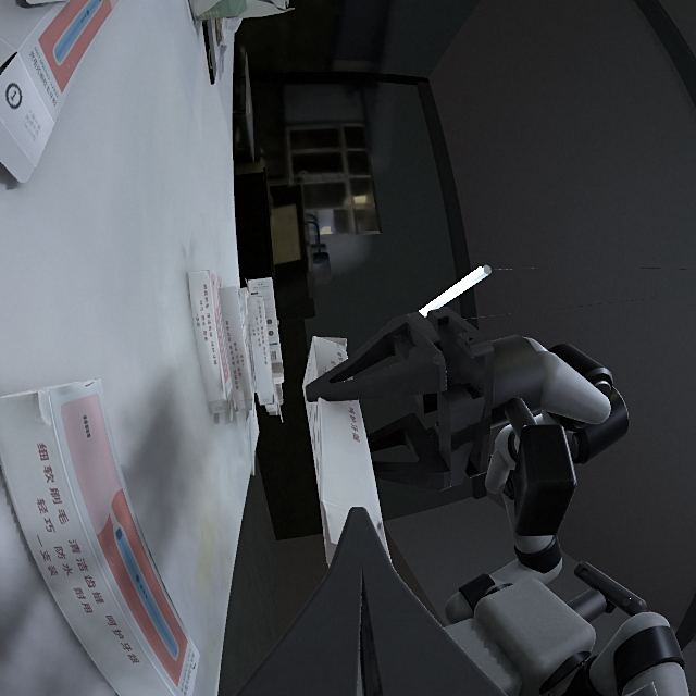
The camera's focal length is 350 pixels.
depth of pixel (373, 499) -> Approximately 14.2 centimeters.
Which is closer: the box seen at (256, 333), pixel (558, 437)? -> Pixel (558, 437).
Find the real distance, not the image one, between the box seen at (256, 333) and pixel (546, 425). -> Approximately 51.5 centimeters.
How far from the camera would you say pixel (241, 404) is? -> Approximately 51.7 centimeters.
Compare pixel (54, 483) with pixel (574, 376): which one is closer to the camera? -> Pixel (54, 483).
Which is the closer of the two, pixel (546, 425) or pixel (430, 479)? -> Pixel (546, 425).
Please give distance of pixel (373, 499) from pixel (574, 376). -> Approximately 15.9 centimeters.
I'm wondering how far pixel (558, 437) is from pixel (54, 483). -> Approximately 20.7 centimeters.
